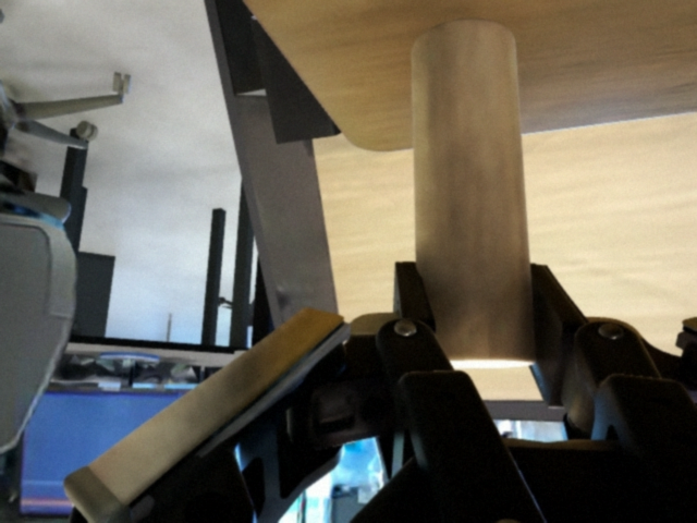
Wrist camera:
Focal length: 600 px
Which has the larger distance to the camera, the surface at (662, 131) or the wooden column @ (465, 99)?
[A] the surface at (662, 131)
[B] the wooden column @ (465, 99)
=> A
How far away from the viewer does the surface at (680, 369) sit?
[A] 4.1 cm
[B] 11.8 cm
[C] 7.0 cm
[D] 19.9 cm
=> B
Work out how far the surface at (210, 17) is from the camera's viewpoint.
[A] 18.9 cm
[B] 50.4 cm
[C] 30.8 cm
=> C
